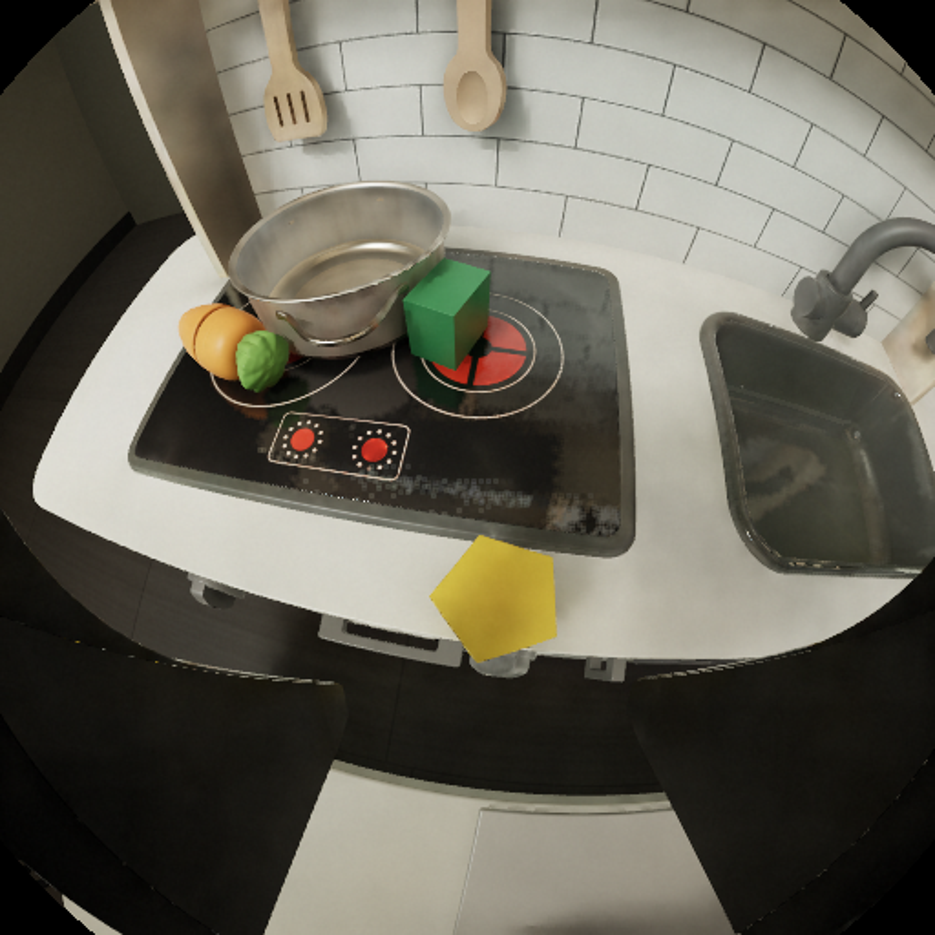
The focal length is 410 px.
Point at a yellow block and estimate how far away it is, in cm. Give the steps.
Pixel: (503, 576)
Endpoints: (440, 612), (553, 574)
Span in pixels = sqrt((553 - 440)**2 + (612 - 574)**2) = 119 px
True span ~ 3.7 cm
Depth = focal length * true span / span in pixels = 410 * 3.7 / 119 = 12.7 cm
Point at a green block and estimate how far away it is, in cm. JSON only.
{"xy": [455, 315], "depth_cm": 17.0}
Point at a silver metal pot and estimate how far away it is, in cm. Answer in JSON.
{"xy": [347, 254], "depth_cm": 24.8}
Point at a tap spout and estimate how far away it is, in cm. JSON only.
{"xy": [844, 274], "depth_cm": 18.0}
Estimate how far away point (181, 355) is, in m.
0.22
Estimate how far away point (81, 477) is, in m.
0.18
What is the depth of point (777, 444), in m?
0.26
